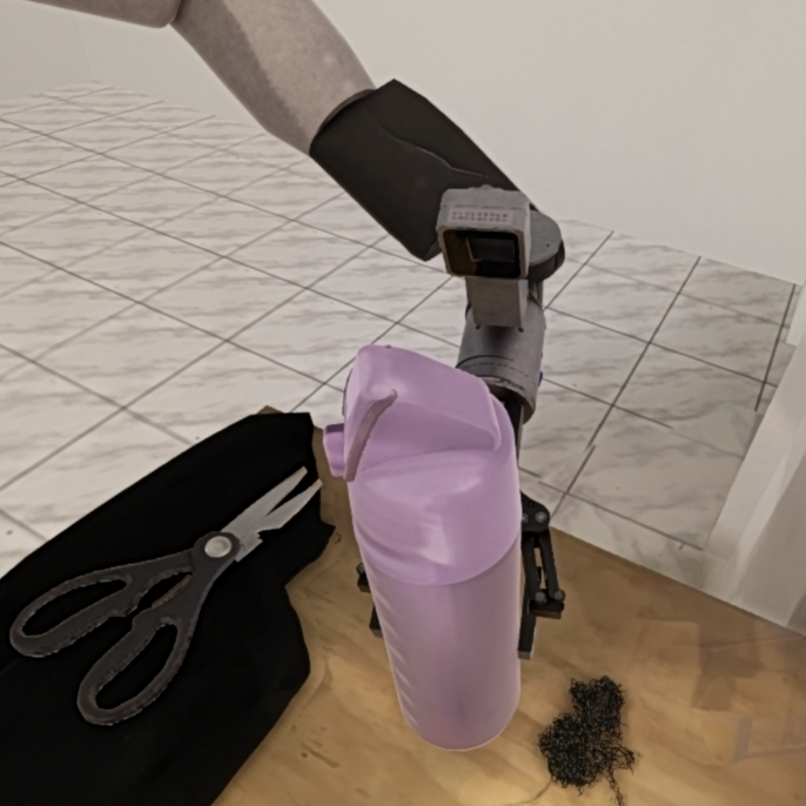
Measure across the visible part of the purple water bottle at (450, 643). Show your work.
Physical size: about 6.4 cm
Edges: (387, 653), (519, 634)
Apparent size = sqrt((519 - 387)^2 + (653 - 634)^2) = 133 px
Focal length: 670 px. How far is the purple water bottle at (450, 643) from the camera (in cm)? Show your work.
Distance = focal length * physical size / apparent size = 670 * 6.4 / 133 = 32.2 cm
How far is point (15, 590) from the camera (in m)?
0.444
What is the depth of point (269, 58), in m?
0.463
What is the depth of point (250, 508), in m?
0.488
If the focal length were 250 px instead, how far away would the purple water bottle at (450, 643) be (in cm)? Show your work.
Distance = focal length * physical size / apparent size = 250 * 6.4 / 133 = 12.0 cm
